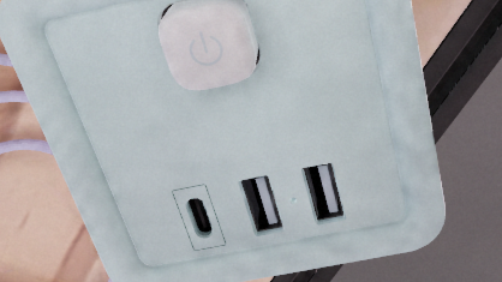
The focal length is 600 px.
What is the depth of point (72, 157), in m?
0.10
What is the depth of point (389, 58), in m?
0.10
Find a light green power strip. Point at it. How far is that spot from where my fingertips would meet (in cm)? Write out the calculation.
Where the fingertips would meet: pixel (245, 182), depth ≈ 9.9 cm
Light green power strip: pixel (207, 145), depth ≈ 10.5 cm
Ahead = object depth − fingertip depth = 10.5 − 9.9 = 0.6 cm
Right of the fingertips ≈ -0.7 cm
Down from the fingertips ≈ -0.5 cm
Total distance = √(ahead² + right² + down²) = √(0.6² + (-0.7)² + (-0.5)²) = 1.0 cm
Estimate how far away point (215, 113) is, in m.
0.10
